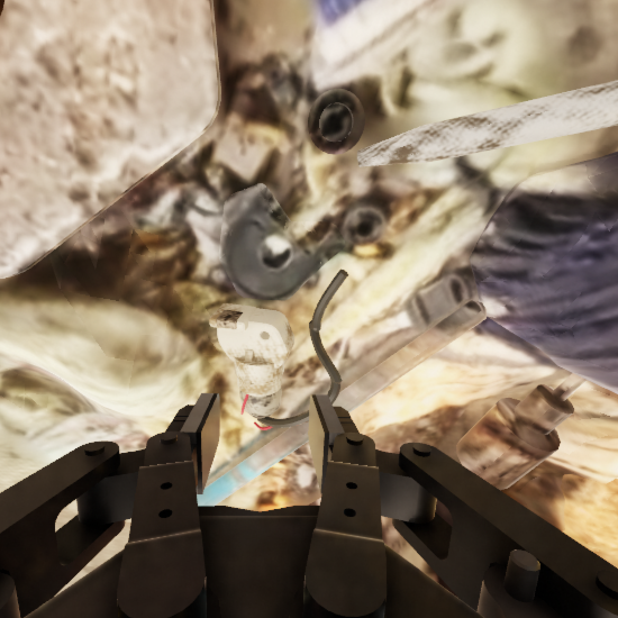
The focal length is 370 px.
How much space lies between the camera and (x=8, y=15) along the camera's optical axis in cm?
11.9

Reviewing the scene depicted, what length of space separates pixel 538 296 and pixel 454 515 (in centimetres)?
14.8

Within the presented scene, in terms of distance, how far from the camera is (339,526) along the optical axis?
6.6cm

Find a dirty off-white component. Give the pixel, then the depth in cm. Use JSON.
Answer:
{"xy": [260, 337], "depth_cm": 21.2}

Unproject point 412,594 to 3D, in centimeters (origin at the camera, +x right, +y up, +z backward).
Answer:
(1.7, -4.8, -5.9)

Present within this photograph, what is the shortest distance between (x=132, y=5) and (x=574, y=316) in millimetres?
217

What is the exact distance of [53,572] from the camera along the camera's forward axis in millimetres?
76

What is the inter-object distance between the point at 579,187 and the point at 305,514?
19.1 cm

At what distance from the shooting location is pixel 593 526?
0.881 ft

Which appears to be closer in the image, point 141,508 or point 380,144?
point 141,508

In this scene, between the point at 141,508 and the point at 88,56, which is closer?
the point at 141,508

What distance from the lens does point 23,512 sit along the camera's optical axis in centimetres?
7.0

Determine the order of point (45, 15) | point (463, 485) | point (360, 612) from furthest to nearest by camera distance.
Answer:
point (45, 15) > point (463, 485) > point (360, 612)

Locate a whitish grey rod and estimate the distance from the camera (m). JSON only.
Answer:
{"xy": [585, 108], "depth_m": 0.161}

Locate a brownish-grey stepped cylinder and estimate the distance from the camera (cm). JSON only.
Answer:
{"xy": [510, 435], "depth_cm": 23.7}

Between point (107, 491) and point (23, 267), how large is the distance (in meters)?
0.110

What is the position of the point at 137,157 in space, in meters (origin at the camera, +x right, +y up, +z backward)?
(-0.064, 0.054, -0.141)

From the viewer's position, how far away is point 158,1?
0.124 m

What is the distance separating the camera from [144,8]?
12.4 centimetres

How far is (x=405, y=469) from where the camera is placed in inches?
4.00

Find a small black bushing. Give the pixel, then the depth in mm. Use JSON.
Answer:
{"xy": [336, 106], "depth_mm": 174}
